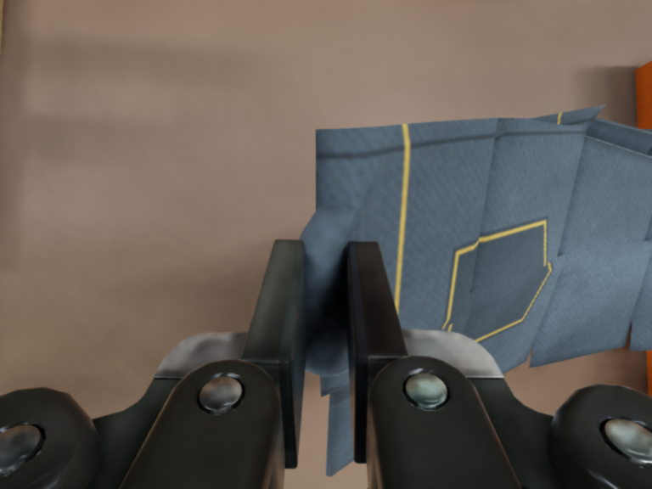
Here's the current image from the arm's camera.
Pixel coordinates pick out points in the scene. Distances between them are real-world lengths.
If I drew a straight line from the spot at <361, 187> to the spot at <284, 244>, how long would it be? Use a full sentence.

distance from the spot at <361, 187> to the spot at <284, 244> is roughly 2.3 cm

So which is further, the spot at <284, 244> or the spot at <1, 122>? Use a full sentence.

As for the spot at <284, 244> and the spot at <1, 122>, the farther away is the spot at <1, 122>.

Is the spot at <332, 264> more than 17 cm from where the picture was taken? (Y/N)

N

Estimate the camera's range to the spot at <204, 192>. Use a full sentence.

Looking through the camera, the spot at <204, 192> is about 32.2 cm away.

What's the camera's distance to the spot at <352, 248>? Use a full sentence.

From the viewpoint of this photo, the spot at <352, 248> is 7.6 cm away.

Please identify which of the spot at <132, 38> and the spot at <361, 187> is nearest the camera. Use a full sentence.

Comparing the spot at <132, 38> and the spot at <361, 187>, the smaller distance from the camera belongs to the spot at <361, 187>.

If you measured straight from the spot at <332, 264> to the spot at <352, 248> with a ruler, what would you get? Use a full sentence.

As the crow flies, the spot at <332, 264> to the spot at <352, 248> is 0.6 cm.

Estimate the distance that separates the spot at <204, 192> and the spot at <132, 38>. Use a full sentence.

The spot at <204, 192> and the spot at <132, 38> sit about 15.3 cm from each other.

